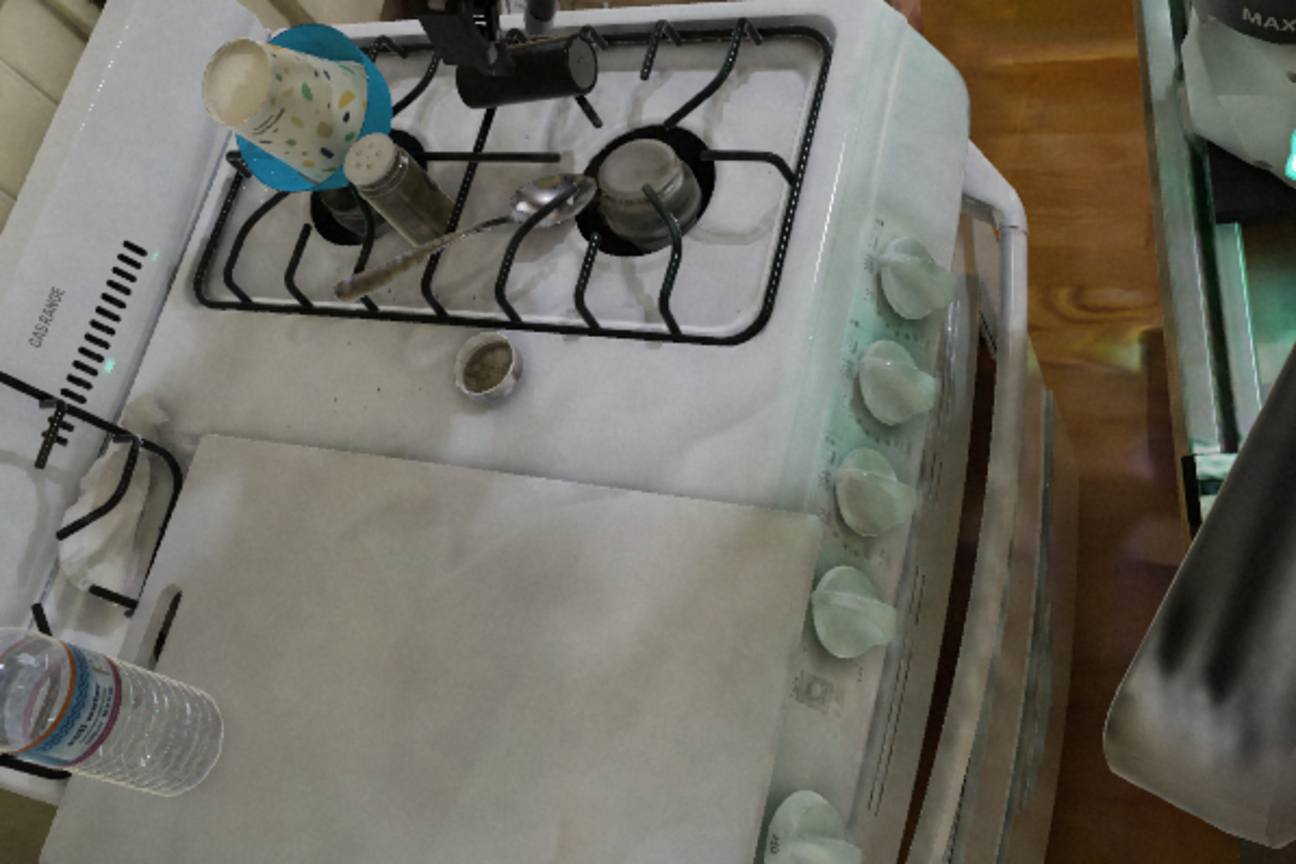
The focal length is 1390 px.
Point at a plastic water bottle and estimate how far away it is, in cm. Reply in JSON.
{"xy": [94, 693], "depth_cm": 73.9}
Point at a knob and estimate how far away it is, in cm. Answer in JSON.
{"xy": [886, 502], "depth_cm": 79.8}
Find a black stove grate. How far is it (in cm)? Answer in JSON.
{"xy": [754, 33], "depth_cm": 90.9}
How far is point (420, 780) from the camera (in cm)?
77.0
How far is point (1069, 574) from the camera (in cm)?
144.6
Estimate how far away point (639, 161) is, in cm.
92.7
